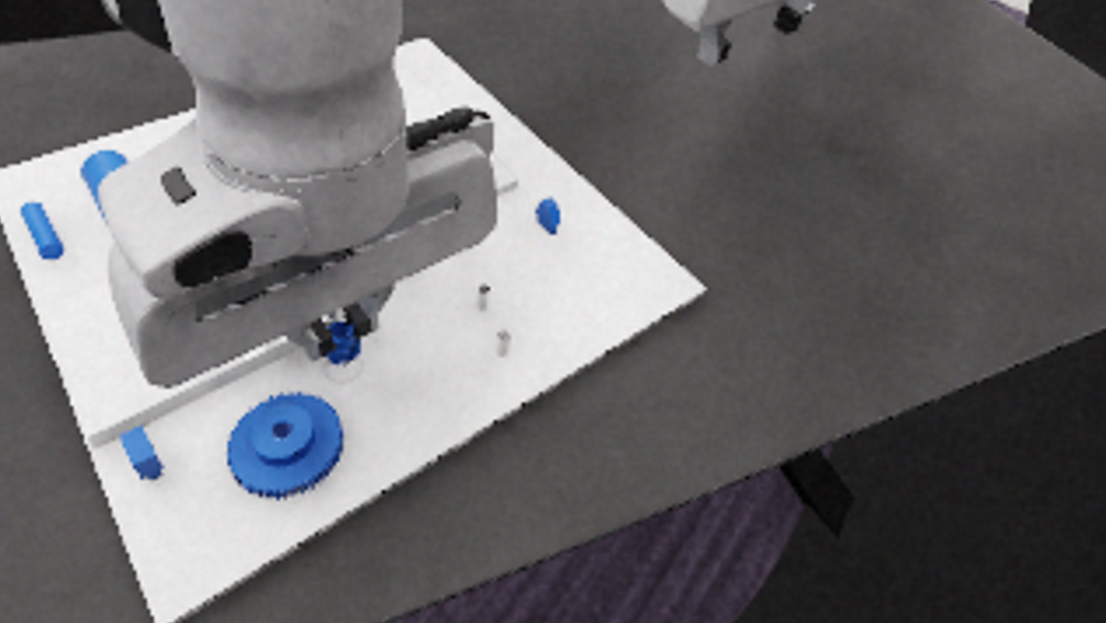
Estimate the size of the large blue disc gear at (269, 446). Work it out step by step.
True span ≈ 6.3 cm
Edges: (227, 446), (343, 446)
Span in pixels = 343 - 227 = 116 px
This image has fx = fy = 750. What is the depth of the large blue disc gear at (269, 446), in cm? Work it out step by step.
Depth = focal length * true span / span in pixels = 750 * 6.3 / 116 = 40.7 cm
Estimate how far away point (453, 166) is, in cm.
38.6
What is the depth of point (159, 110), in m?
0.639
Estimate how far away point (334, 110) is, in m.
0.286
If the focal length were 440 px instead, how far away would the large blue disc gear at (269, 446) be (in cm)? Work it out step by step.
Depth = focal length * true span / span in pixels = 440 * 6.3 / 116 = 23.9 cm
